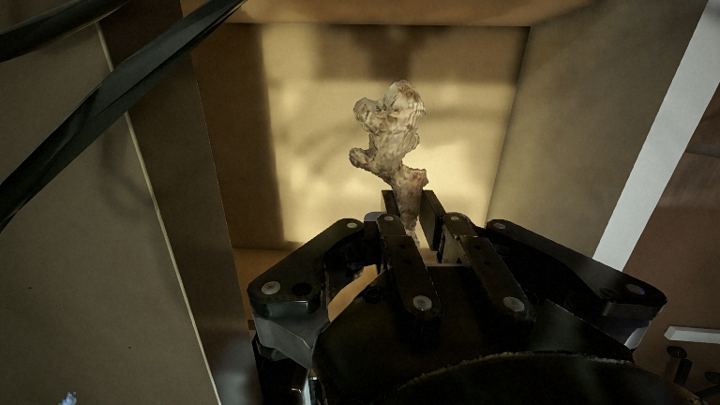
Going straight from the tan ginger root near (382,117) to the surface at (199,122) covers 8.3 cm.
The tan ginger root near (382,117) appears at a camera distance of 13.1 cm.
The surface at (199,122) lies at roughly 11.6 cm from the camera.
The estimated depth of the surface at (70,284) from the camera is 11.2 cm.
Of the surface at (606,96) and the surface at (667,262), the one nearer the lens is the surface at (606,96).
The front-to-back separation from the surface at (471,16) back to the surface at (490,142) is 6.3 cm.
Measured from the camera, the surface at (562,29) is 17.2 cm away.
